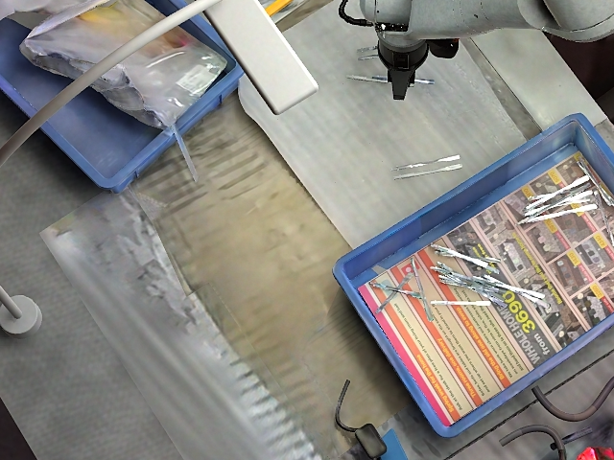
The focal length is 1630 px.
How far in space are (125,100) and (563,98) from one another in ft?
2.148

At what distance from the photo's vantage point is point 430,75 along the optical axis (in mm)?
2468

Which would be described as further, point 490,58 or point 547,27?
point 490,58

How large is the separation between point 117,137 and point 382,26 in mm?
501

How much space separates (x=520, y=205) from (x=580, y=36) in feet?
1.604

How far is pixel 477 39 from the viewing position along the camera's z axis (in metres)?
2.482

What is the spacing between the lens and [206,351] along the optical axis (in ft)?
7.711

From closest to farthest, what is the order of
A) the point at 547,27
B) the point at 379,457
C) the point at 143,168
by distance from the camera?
the point at 547,27
the point at 379,457
the point at 143,168

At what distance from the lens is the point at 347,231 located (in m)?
2.394

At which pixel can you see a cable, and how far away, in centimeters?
[602,394], 225.3 centimeters

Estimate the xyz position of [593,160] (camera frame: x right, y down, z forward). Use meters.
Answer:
(0.419, -0.102, 2.379)

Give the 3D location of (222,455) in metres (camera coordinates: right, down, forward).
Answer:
(-0.120, 0.319, 2.299)

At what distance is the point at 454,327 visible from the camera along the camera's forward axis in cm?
233.0

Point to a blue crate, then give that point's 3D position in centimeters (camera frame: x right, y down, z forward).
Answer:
[530, 164], at (32.9, -9.7, 239.7)

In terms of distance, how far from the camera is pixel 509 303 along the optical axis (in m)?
2.342

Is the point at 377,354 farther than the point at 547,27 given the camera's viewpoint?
Yes

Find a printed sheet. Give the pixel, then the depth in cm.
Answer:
(448, 368), 230.7 cm

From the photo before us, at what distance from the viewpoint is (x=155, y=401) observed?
2.331 metres

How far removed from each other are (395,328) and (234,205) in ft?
1.010

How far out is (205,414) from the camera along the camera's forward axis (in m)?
2.320
